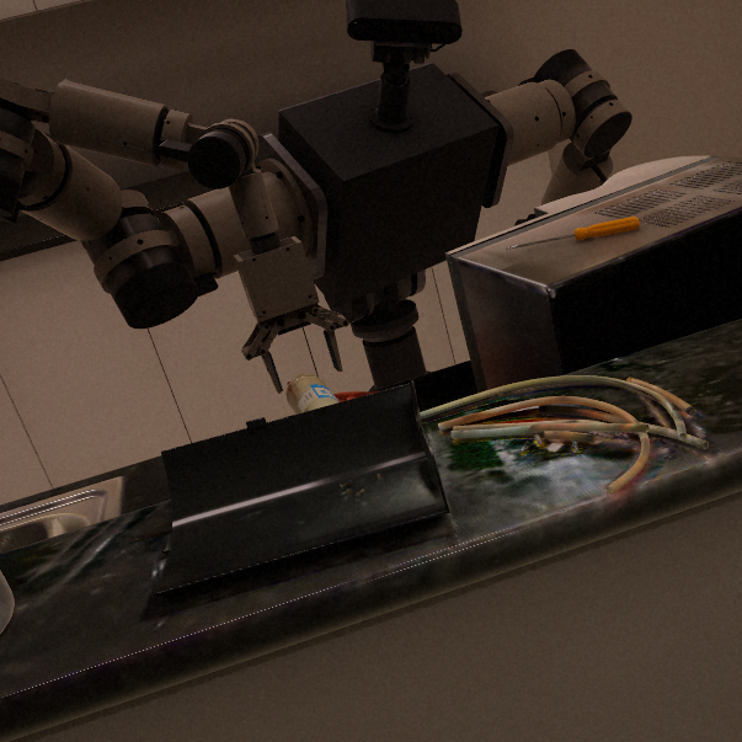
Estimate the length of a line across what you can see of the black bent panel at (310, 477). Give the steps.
Actual size ≈ 21.2 cm
Edge pixels: (172, 516), (429, 444)
Size in pixels = sqrt((429 - 172)^2 + (516 - 444)^2) = 267 px
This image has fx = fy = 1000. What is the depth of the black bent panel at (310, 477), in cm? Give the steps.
Distance from the camera = focal length * actual size / size in pixels = 1000 * 21.2 / 267 = 79.4 cm
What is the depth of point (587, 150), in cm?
175.6
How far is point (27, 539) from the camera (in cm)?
131.6
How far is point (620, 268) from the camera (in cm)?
93.9
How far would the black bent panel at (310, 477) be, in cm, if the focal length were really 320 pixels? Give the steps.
Distance from the camera = focal length * actual size / size in pixels = 320 * 21.2 / 267 = 25.4 cm
